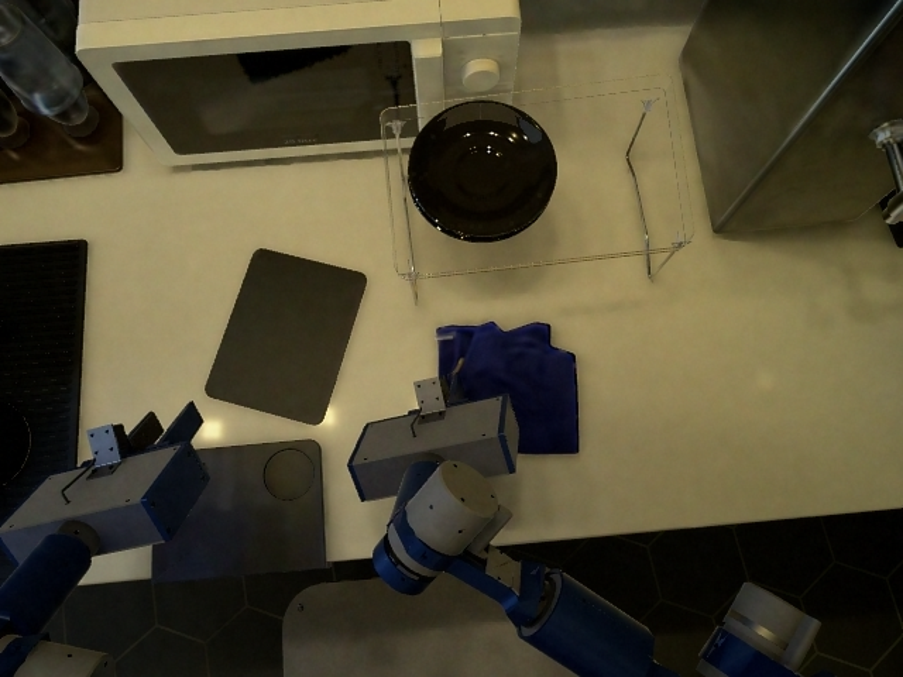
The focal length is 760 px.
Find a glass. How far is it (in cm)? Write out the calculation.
Pixel: (40, 81)
Edges: (17, 95), (61, 52)
Size in pixels = √((61 − 17)² + (95 − 52)²) = 62 px
Physical size ≈ 7.1 cm
Depth = focal length × physical size ÷ size in pixels = 760 × 7.1 ÷ 62 = 87.0 cm
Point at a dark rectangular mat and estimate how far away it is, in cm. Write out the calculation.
Pixel: (253, 360)
Edges: (261, 411), (309, 259)
Size in pixels = √((309 − 261)² + (411 − 259)²) = 159 px
Physical size ≈ 19.8 cm
Depth = focal length × physical size ÷ size in pixels = 760 × 19.8 ÷ 159 = 94.6 cm
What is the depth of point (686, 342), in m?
0.930
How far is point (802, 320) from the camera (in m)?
0.935
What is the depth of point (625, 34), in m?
1.042
